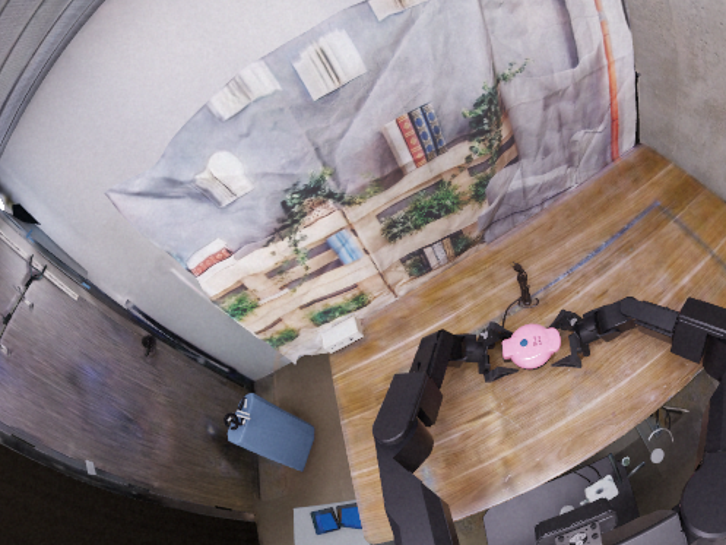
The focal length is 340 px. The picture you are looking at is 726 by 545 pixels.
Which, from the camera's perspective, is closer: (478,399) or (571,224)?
(478,399)

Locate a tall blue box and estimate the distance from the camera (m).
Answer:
(276,431), 1.710 m

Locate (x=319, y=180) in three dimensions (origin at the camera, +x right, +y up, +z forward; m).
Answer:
(-0.103, 0.218, 0.775)

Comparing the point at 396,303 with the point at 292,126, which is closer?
the point at 292,126

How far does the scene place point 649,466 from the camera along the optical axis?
949mm

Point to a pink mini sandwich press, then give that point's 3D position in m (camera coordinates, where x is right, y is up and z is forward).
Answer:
(529,348), at (0.417, -0.190, 0.760)

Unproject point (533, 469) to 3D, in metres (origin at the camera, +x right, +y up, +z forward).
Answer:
(0.412, -0.467, 0.639)

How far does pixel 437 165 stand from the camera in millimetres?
846

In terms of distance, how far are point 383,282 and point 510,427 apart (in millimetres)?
574

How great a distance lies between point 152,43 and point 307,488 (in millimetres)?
2490

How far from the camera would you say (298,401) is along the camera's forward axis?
87.08 inches

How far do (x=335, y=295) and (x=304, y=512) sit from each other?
1185 mm

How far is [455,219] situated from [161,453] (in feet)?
6.257

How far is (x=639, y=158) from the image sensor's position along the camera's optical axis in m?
0.919

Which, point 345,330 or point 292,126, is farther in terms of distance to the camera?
point 345,330

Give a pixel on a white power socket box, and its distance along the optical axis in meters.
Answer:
[341,336], 1.138 meters

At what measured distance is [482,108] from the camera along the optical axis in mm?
742

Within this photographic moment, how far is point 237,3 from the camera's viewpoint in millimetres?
1006

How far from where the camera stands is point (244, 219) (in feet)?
2.709

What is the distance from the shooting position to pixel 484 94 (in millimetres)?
717
